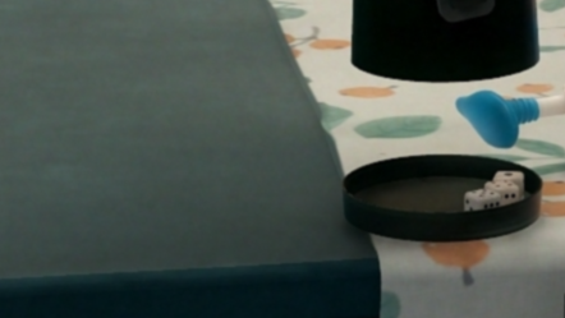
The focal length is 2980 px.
the spot at pixel (168, 146) depth estimate: 1.37 meters
which farther the spot at pixel (216, 23) or the spot at pixel (329, 189): The spot at pixel (216, 23)
the spot at pixel (540, 67) observed depth: 1.49 meters
the spot at pixel (173, 221) depth from viewpoint: 1.26 meters
camera range to the spot at pixel (69, 42): 1.55 meters
3D dist the spot at pixel (329, 189) to the spot at pixel (540, 67): 0.23 meters
the spot at pixel (63, 18) z distance from camera: 1.60 meters
